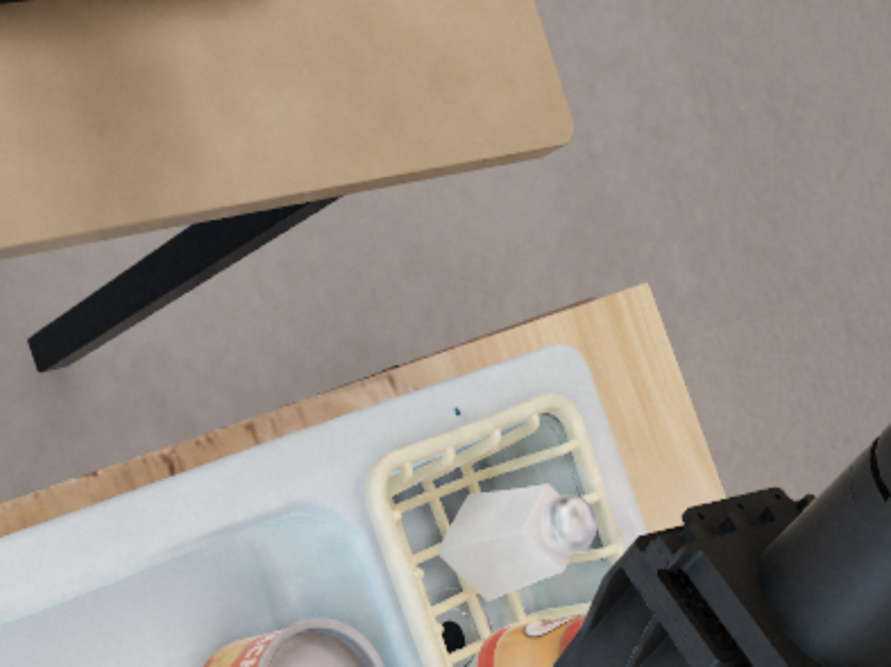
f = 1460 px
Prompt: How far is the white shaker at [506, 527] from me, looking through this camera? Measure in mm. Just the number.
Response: 660

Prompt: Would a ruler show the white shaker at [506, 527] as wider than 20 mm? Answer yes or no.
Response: yes

